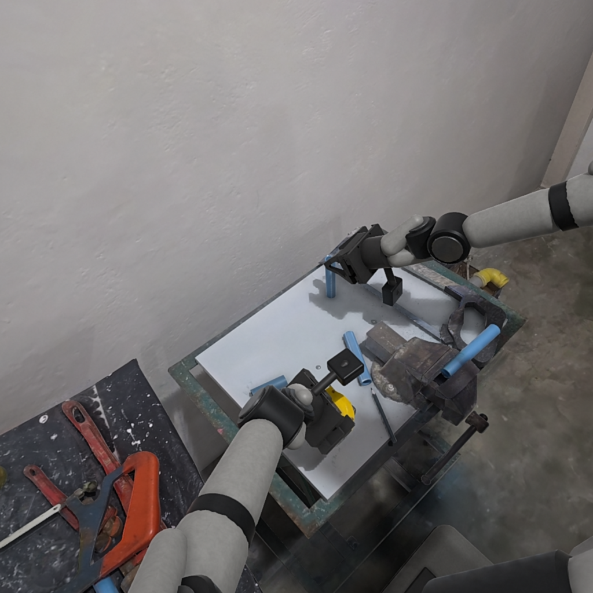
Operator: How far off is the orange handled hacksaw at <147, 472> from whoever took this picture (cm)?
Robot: Approximately 63.1 centimetres.
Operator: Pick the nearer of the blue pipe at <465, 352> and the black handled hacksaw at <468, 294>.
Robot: The blue pipe.
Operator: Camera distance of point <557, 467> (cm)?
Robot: Approximately 151.1 centimetres.
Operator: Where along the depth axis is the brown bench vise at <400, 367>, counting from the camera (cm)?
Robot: Approximately 81.5 centimetres.
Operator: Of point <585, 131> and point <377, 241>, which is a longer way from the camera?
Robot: Point <585, 131>.
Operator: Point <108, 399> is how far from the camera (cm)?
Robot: Approximately 74.8 centimetres.
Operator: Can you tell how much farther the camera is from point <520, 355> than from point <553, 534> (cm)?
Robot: Approximately 39.3 centimetres.
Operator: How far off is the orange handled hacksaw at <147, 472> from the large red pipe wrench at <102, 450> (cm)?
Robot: Approximately 9.8 centimetres.
